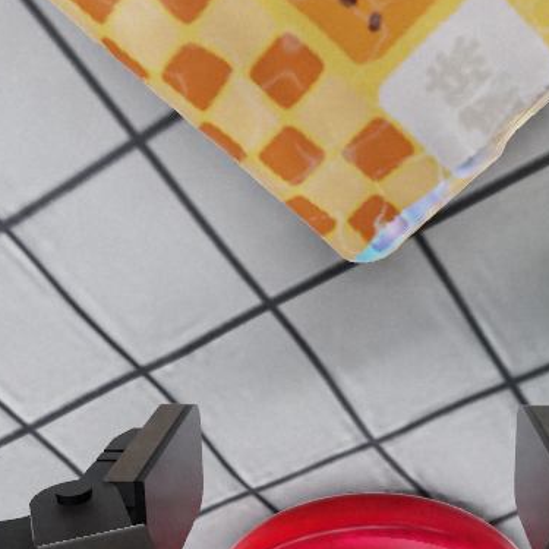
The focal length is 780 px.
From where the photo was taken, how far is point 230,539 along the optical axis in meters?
0.227

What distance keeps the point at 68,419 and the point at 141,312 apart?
43 mm

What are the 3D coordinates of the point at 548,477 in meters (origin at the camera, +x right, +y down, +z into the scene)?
(0.044, 0.033, 0.122)

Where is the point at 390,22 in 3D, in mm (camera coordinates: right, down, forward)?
(18, -40, 123)

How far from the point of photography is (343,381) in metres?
0.192

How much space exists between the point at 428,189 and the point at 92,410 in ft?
0.368

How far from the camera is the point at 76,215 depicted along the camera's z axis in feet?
0.571

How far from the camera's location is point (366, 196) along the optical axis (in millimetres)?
142

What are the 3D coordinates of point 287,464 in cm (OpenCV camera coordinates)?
(0.4, 5.0, 20.6)

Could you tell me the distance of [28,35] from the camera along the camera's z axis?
15.7 centimetres

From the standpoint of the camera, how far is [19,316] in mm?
190

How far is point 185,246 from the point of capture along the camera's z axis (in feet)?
0.578

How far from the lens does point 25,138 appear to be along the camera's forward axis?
16.7cm

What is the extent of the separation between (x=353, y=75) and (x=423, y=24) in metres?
0.014

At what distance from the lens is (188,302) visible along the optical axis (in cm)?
18.4
